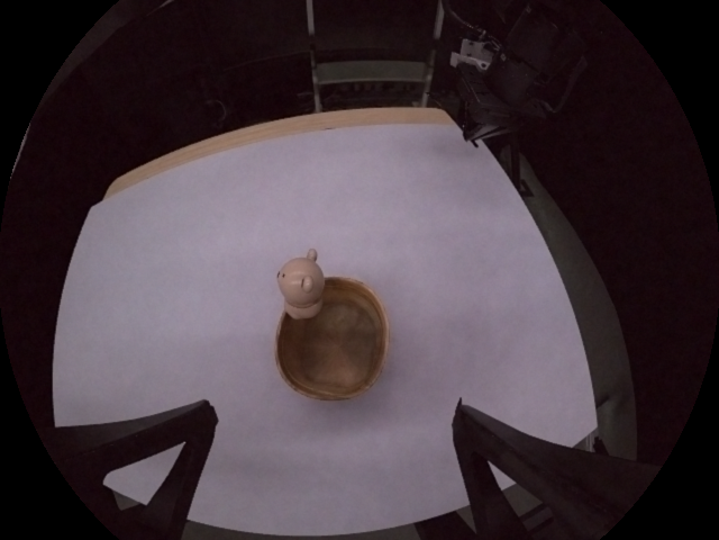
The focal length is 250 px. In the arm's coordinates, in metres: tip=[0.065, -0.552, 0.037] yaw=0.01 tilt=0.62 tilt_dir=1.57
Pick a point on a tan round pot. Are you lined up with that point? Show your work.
Tan round pot: pixel (344, 362)
Where the gripper would land if lowered straight down: (345, 399)
Gap right in the picture ≈ -0.001 m
Gap up in the picture ≈ 0.032 m
Picture right, in the arm's axes = (cos(yaw), sin(yaw)) = (cos(0.01), sin(0.01)) = (1.000, 0.010)
Picture up, in the arm's axes = (-sin(yaw), cos(yaw)) = (-0.010, 1.000)
Move = gap right × picture right + gap up × picture up = -0.001 × (1.000, 0.010) + 0.032 × (-0.010, 1.000) = (-0.001, 0.032) m
Goal = tip + move = (0.065, -0.552) + (-0.001, 0.032) = (0.064, -0.520) m
Distance to move = √((-0.001)² + 0.032²) = 0.032 m
Lined up (within 0.02 m)? 0.032 ≥ 0.02, so no
